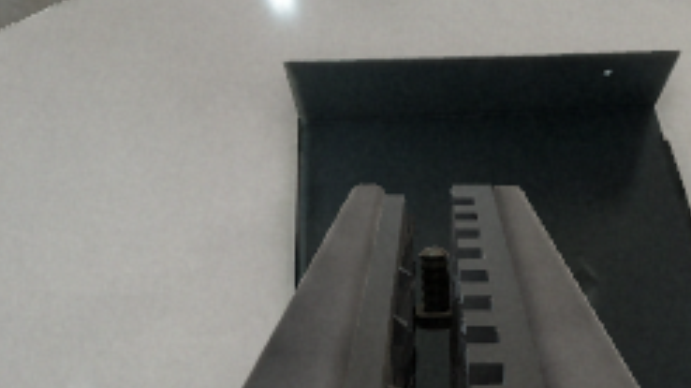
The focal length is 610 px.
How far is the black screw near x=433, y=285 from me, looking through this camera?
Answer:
Around 0.065 m.
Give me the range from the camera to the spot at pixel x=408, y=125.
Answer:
Around 0.300 m.
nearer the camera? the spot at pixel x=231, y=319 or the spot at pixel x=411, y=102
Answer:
The spot at pixel x=231, y=319.
